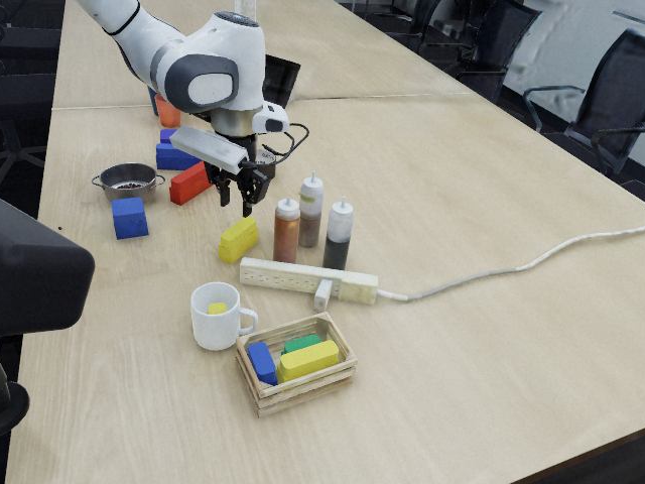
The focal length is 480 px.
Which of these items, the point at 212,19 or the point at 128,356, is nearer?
the point at 212,19

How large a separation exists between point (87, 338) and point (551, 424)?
759 millimetres

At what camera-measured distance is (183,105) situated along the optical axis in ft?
2.275

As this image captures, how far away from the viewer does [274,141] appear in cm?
142.3

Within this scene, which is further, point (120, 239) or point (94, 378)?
point (120, 239)

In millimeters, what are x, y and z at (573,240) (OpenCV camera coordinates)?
(600, -4, 1123)

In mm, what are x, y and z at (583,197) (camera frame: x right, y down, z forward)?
(743, -128, 1342)

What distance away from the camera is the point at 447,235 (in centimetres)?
112.6

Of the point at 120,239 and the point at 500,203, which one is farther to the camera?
the point at 500,203

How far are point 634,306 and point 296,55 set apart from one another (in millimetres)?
1652

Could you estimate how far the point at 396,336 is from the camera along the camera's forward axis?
0.859 m

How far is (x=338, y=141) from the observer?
4.809 ft

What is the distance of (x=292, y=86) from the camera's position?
159.9 cm

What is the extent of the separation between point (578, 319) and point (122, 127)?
1278 millimetres

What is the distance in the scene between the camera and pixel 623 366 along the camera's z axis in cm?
85.1

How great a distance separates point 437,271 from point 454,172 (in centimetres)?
47.0

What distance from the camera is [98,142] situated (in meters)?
1.311
